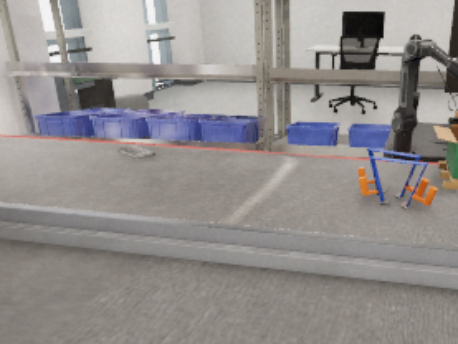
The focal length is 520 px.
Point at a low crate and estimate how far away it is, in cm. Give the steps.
Pixel: (329, 129)
Edges: (287, 132), (336, 134)
Size in pixels = sqrt((336 - 287)^2 + (134 - 132)^2) = 49 px
Real size ≈ 36.8 cm
Distance = focal length * real size / size in pixels = 520 * 36.8 / 49 = 390.5 cm
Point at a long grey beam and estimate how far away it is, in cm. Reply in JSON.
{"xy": [227, 237], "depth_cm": 116.6}
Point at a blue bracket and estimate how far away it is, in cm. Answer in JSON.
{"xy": [364, 191], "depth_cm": 153.6}
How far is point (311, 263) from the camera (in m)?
1.121
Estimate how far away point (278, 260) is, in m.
1.136
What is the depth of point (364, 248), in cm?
110.2
